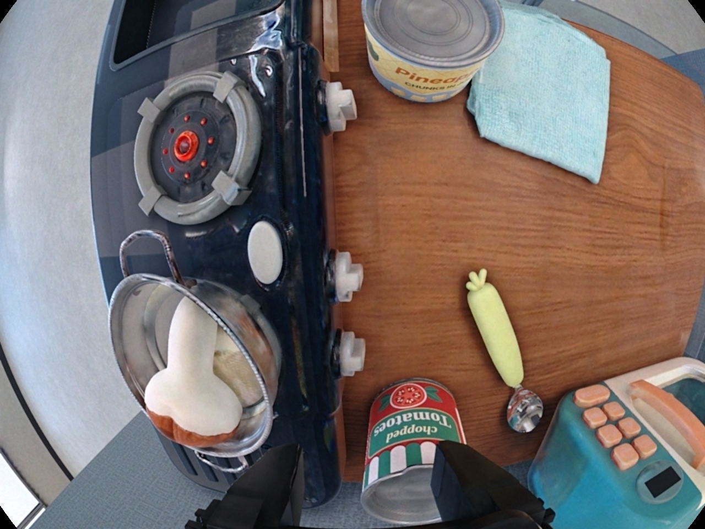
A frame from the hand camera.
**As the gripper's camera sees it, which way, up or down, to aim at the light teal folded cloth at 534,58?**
up

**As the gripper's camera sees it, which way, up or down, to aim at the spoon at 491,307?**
up

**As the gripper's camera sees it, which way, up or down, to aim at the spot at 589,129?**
up

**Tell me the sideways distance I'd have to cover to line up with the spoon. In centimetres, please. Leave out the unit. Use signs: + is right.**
+7.8

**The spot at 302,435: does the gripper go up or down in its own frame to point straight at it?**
down

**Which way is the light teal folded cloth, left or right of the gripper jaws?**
right

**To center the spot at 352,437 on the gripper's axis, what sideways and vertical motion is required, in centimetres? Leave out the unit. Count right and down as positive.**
[-0.6, +5.0]

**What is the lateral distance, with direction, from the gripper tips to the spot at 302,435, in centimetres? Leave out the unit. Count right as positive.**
-3.8

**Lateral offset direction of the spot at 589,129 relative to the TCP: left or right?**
right

